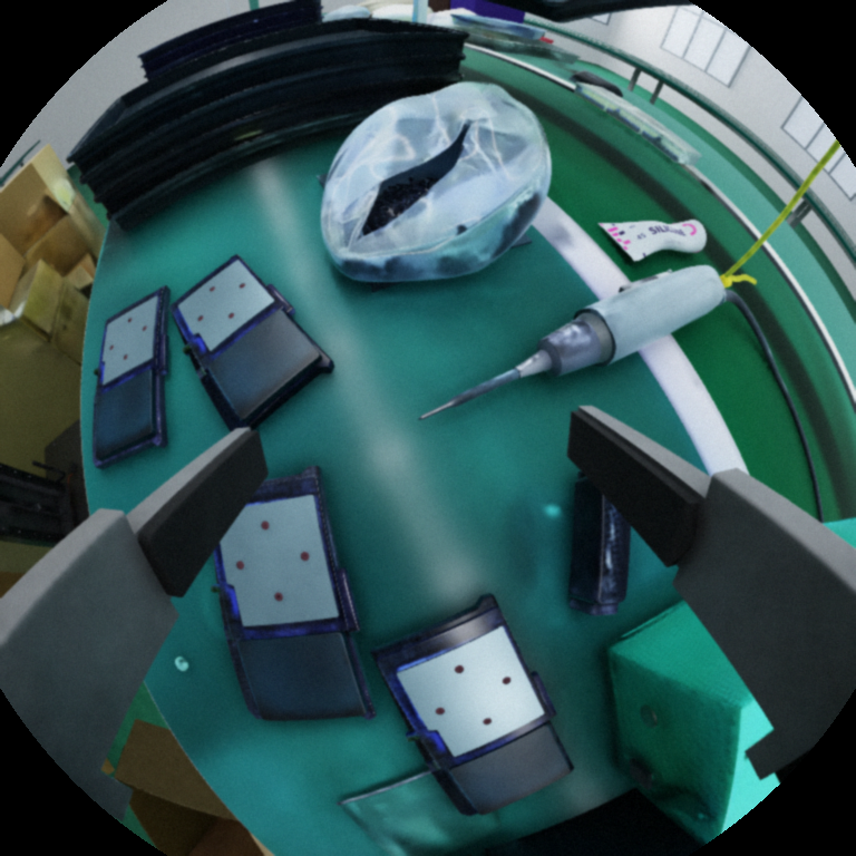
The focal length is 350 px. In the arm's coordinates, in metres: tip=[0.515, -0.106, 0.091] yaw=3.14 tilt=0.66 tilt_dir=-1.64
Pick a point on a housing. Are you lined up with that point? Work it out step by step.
Housing: at (270, 550)
Where the gripper would land, going straight down: (411, 491)
Gap right in the image ≈ -0.065 m
Gap up in the image ≈ -0.026 m
Image right, in the arm's axes = (cos(yaw), sin(yaw)) = (cos(3.14), sin(3.14)) = (-1.000, 0.002)
Image up, in the arm's axes = (-sin(yaw), cos(yaw)) = (-0.002, -1.000)
Move = gap right × image right + gap up × image up = -0.065 × (-1.000, 0.002) + (-0.026) × (-0.002, -1.000) = (0.065, 0.026) m
Goal = tip + move = (0.515, -0.106) + (0.065, 0.026) = (0.580, -0.080) m
Length of the move = √(0.065² + 0.026²) = 0.070 m
Lined up (within 0.02 m)? 0.070 ≥ 0.02, so no
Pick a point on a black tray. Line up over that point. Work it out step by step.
Black tray: at (326, 83)
Where the gripper would land, going straight down: (411, 491)
Gap right in the image ≈ -0.068 m
Gap up in the image ≈ 0.354 m
Image right, in the arm's axes = (cos(yaw), sin(yaw)) = (cos(3.14), sin(3.14)) = (-1.000, 0.002)
Image up, in the arm's axes = (-sin(yaw), cos(yaw)) = (-0.002, -1.000)
Move = gap right × image right + gap up × image up = -0.068 × (-1.000, 0.002) + 0.354 × (-0.002, -1.000) = (0.067, -0.354) m
Goal = tip + move = (0.515, -0.106) + (0.067, -0.354) = (0.582, -0.460) m
Length of the move = √(0.067² + (-0.354)²) = 0.360 m
Lined up to begin with (within 0.02 m)? 0.360 ≥ 0.02, so no
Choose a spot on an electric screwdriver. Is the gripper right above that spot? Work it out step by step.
Electric screwdriver: at (586, 337)
Where the gripper would land, going straight down: (411, 491)
Gap right in the image ≈ 0.093 m
Gap up in the image ≈ 0.066 m
Image right, in the arm's axes = (cos(yaw), sin(yaw)) = (cos(3.14), sin(3.14)) = (-1.000, 0.002)
Image up, in the arm's axes = (-sin(yaw), cos(yaw)) = (-0.002, -1.000)
Move = gap right × image right + gap up × image up = 0.093 × (-1.000, 0.002) + 0.066 × (-0.002, -1.000) = (-0.093, -0.066) m
Goal = tip + move = (0.515, -0.106) + (-0.093, -0.066) = (0.422, -0.172) m
Length of the move = √((-0.093)² + (-0.066)²) = 0.114 m
Lined up (within 0.02 m)? 0.114 ≥ 0.02, so no
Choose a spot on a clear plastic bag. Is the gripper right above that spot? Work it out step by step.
Clear plastic bag: at (482, 118)
Where the gripper would land, going straight down: (411, 491)
Gap right in the image ≈ 0.056 m
Gap up in the image ≈ 0.223 m
Image right, in the arm's axes = (cos(yaw), sin(yaw)) = (cos(3.14), sin(3.14)) = (-1.000, 0.002)
Image up, in the arm's axes = (-sin(yaw), cos(yaw)) = (-0.002, -1.000)
Move = gap right × image right + gap up × image up = 0.056 × (-1.000, 0.002) + 0.223 × (-0.002, -1.000) = (-0.056, -0.223) m
Goal = tip + move = (0.515, -0.106) + (-0.056, -0.223) = (0.459, -0.329) m
Length of the move = √((-0.056)² + (-0.223)²) = 0.230 m
Lined up (within 0.02 m)? 0.230 ≥ 0.02, so no
